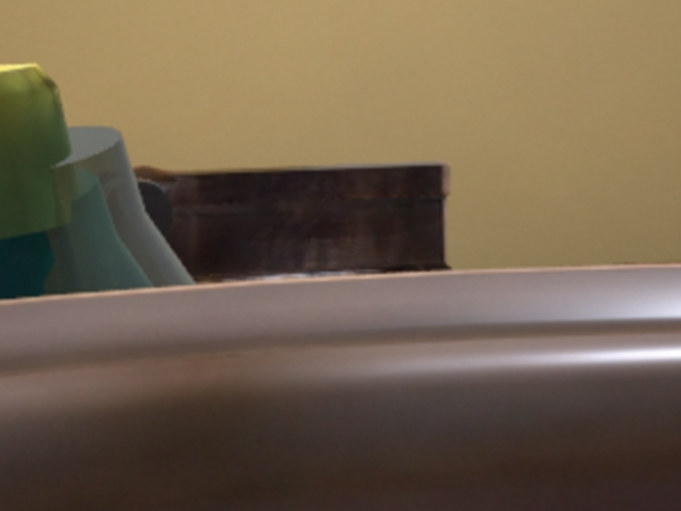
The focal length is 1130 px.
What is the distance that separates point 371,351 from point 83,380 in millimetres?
16

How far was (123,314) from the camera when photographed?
0.069 meters

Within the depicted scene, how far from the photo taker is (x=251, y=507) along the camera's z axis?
61mm

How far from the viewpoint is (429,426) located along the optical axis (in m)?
0.064

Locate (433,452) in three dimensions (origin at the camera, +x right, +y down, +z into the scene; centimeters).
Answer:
(0.5, 1.1, 6.3)

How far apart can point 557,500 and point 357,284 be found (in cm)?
1.8

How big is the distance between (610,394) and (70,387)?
30 millimetres

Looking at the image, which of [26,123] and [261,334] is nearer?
[261,334]

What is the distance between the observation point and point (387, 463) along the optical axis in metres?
0.063

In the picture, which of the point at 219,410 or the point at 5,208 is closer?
the point at 219,410

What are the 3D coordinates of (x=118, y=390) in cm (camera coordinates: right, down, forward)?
(-1.2, 0.7, 6.1)

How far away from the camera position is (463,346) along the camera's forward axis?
0.217 feet

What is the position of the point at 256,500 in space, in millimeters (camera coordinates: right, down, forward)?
(-5, 13, 61)

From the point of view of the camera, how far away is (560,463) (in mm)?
64

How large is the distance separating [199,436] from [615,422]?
2.3 cm

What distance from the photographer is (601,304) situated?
0.239ft

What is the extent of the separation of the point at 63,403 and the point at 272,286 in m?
0.017

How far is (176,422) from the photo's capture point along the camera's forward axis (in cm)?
6.1

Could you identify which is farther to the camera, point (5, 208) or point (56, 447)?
point (5, 208)

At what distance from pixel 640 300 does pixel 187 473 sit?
0.031 metres

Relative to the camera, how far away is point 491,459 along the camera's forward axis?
64mm
